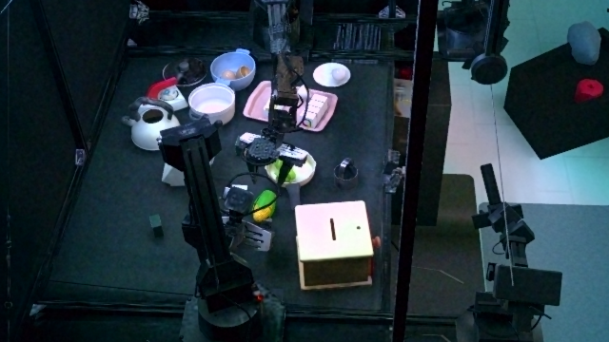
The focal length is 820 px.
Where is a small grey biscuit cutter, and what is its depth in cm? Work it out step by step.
Position in the image: (344, 183)
Endpoints: (334, 173), (357, 173)
Apparent size = 357 - 334 = 23 px
True size ≈ 5.5 cm
Depth = focal length × true size / apparent size = 820 × 5.5 / 23 = 196.1 cm
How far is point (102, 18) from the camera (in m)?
2.138
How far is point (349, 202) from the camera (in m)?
1.734
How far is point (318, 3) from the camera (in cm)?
243.4
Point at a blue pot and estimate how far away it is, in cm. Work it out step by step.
Position in the image: (223, 63)
Endpoints: (213, 79), (254, 63)
Apparent size = √((254 - 213)² + (79 - 63)²) = 44 px
True size ≈ 12.3 cm
Depth = focal length × true size / apparent size = 820 × 12.3 / 44 = 229.2 cm
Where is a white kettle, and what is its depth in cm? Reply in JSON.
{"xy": [146, 133], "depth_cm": 199.0}
